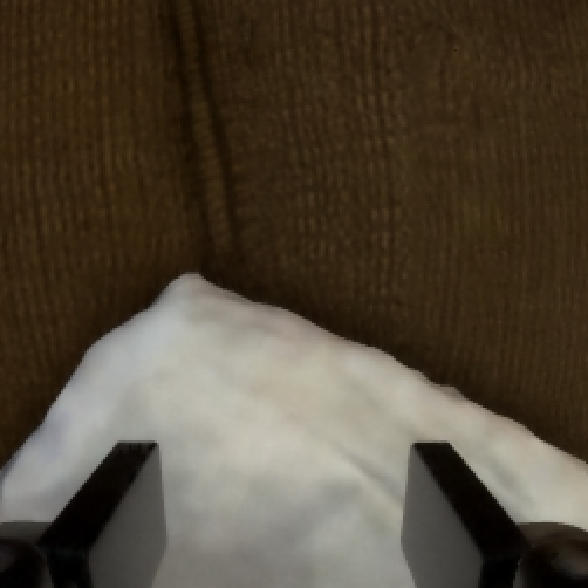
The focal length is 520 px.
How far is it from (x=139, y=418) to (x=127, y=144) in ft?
0.262

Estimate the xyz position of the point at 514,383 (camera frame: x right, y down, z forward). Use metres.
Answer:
(0.070, 0.027, 0.152)

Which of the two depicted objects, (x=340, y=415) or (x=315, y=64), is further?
(x=315, y=64)

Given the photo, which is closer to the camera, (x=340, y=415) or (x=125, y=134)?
(x=340, y=415)

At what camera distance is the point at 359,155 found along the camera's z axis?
144mm

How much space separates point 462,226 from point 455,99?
0.123ft

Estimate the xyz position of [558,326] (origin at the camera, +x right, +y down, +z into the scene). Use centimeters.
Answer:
(8.3, 0.9, 14.9)

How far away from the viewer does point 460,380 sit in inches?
6.08

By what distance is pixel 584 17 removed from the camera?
0.448ft

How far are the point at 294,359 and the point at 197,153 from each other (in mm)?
69

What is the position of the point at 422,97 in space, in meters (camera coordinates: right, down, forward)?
(0.037, -0.058, 0.141)

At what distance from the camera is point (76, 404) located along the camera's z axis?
11.7cm

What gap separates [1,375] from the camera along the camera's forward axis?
133 millimetres

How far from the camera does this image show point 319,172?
0.143 meters

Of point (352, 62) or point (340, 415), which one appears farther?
point (352, 62)

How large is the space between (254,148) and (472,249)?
0.226 ft

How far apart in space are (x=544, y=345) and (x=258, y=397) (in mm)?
92

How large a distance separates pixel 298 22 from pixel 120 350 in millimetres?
110

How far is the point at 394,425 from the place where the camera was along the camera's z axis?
126 millimetres

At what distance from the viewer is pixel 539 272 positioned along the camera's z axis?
147 millimetres

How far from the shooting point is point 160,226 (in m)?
0.148
